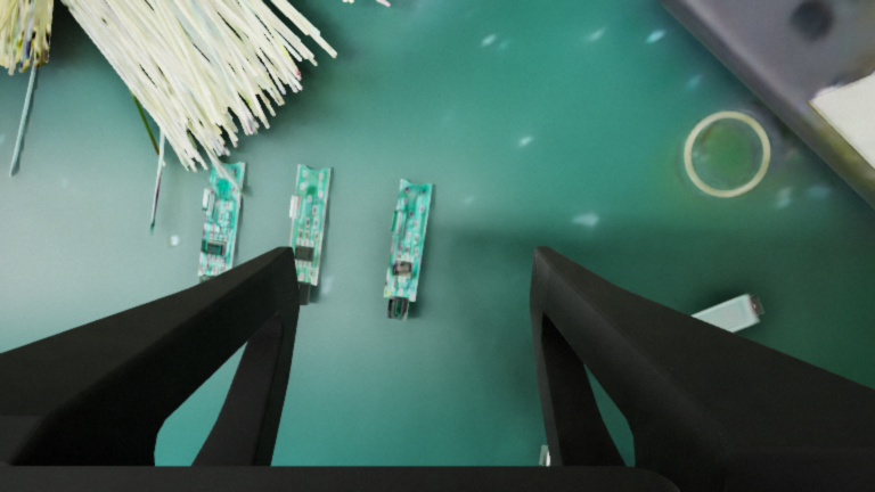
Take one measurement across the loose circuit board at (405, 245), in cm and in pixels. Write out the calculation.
Actual span ≈ 3.5 cm
Opposite edges: (394, 318), (415, 184)
Span in the image = sqrt((415 - 394)^2 + (318 - 184)^2) = 136 px
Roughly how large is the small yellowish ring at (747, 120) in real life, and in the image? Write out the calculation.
Actual span ≈ 2.2 cm
Opposite edges: (696, 185), (758, 123)
Span in the image = sqrt((758 - 696)^2 + (185 - 123)^2) = 88 px
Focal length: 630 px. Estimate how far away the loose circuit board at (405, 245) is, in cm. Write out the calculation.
Depth = focal length * actual span / span in the image = 630 * 3.5 / 136 = 16.2 cm
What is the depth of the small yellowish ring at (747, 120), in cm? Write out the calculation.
Depth = focal length * actual span / span in the image = 630 * 2.2 / 88 = 15.8 cm
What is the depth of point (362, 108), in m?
0.165
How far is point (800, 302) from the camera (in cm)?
16.9
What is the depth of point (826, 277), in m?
0.168
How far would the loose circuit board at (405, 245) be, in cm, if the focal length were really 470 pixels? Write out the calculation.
Depth = focal length * actual span / span in the image = 470 * 3.5 / 136 = 12.1 cm
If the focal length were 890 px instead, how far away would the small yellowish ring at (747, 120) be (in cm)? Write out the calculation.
Depth = focal length * actual span / span in the image = 890 * 2.2 / 88 = 22.3 cm
